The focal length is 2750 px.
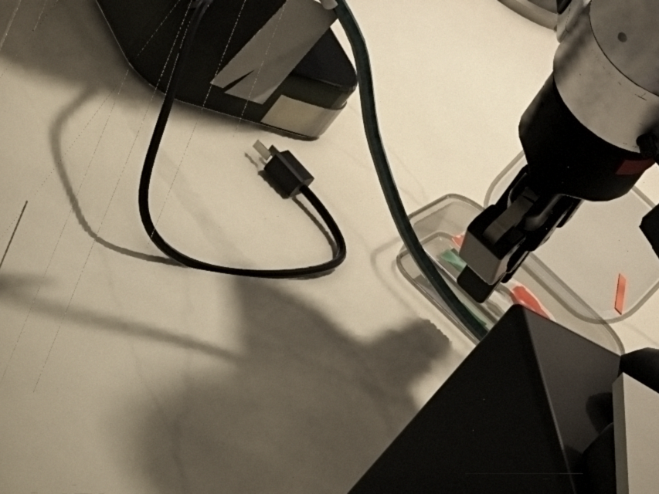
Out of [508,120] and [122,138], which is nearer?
[122,138]

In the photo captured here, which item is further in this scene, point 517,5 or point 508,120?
point 517,5

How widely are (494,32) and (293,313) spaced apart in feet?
1.924

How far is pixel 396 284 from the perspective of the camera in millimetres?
1683

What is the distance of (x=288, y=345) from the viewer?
154.3 centimetres

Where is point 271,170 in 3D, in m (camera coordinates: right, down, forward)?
(-0.035, -0.047, 1.680)

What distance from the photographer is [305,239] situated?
5.423ft

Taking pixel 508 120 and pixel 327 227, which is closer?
pixel 327 227

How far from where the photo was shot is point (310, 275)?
5.303 feet

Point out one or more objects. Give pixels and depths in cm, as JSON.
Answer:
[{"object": "power cord plug", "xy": [297, 184], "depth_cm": 167.3}]

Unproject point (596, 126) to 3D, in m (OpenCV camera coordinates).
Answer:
(0.144, -0.065, 1.488)

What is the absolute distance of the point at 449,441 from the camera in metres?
0.958

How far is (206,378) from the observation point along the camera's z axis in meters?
1.462

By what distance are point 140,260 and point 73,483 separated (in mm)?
226

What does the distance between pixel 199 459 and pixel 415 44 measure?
65.6cm

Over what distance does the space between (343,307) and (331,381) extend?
0.086m

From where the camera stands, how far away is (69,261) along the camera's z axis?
1465mm

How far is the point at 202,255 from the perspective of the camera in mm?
1560
